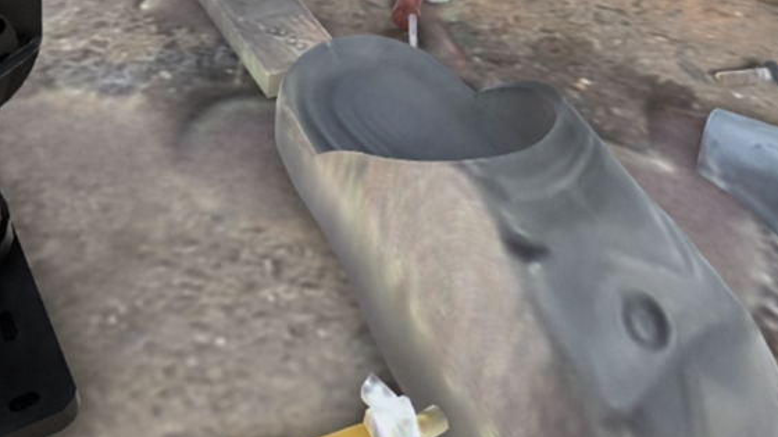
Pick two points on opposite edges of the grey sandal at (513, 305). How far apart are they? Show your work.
True span ≈ 11.5 cm
Edges: (394, 378), (665, 212)
Span in the image = √((665 − 394)² + (378 − 212)²) = 318 px
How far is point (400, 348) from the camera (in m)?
0.320
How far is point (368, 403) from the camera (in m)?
0.306
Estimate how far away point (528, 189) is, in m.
0.305
